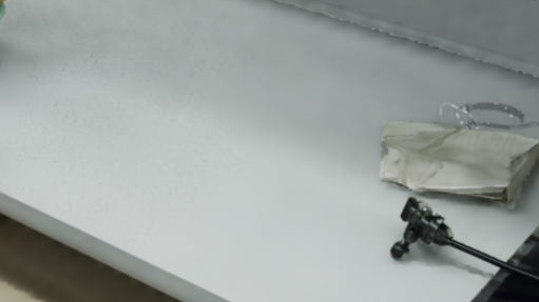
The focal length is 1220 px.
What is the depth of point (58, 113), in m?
1.511
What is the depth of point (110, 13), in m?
1.768
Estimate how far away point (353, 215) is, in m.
1.298
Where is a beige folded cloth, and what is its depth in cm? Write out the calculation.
Position in the image: (420, 152)
Edge pixels: (380, 147), (529, 174)
Apparent size = √((529 − 380)² + (174 − 147)²) = 151 px
Real size ≈ 17.0 cm
Distance from the camera = focal length × real size / apparent size = 1220 × 17.0 / 151 = 137.4 cm
